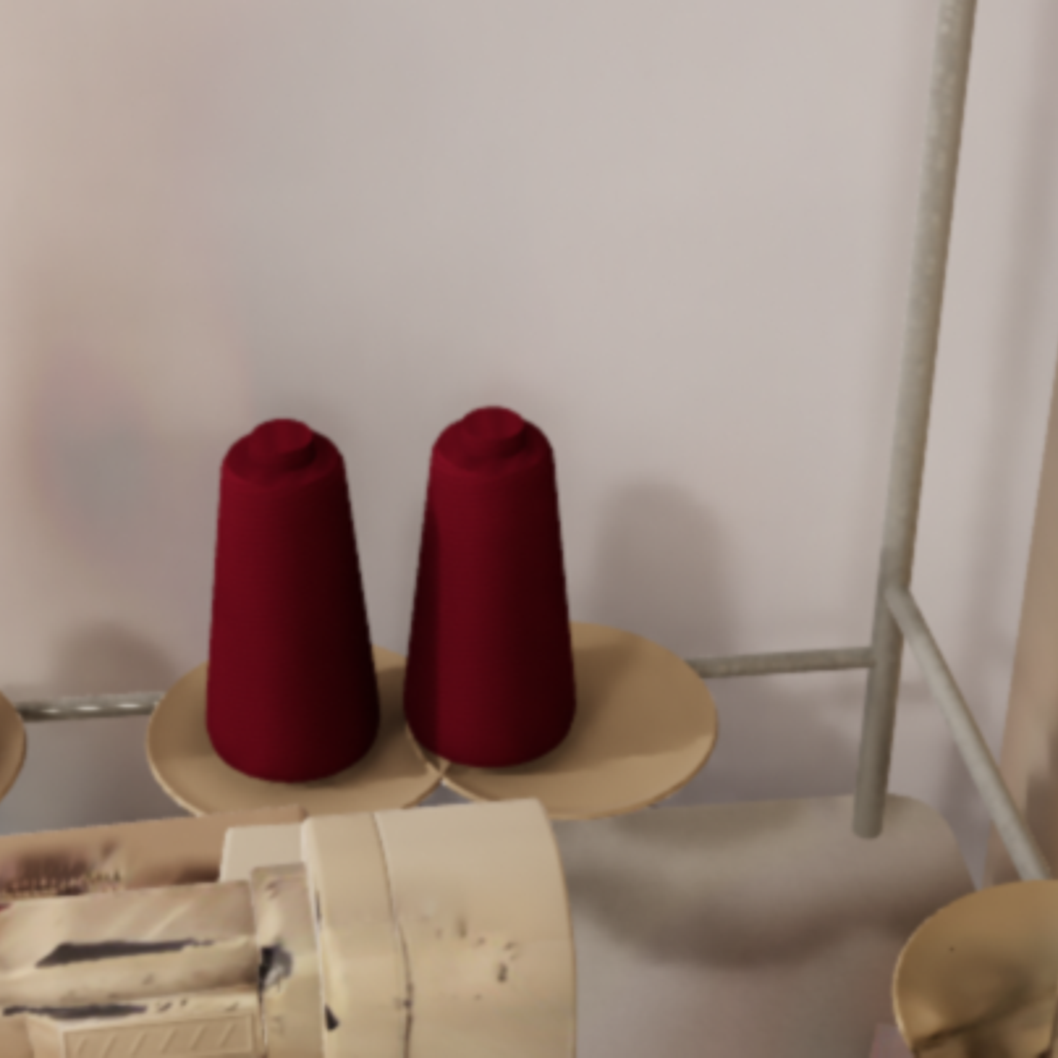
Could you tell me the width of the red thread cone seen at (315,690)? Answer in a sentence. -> The real width of the red thread cone seen at (315,690) is roughly 2.0 inches.
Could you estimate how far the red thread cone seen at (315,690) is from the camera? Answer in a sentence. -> In this image, the depth of the red thread cone seen at (315,690) is roughly 34.5 inches.
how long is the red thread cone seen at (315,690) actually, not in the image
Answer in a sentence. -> Tip to tip, the red thread cone seen at (315,690) measures about 5.0 inches.
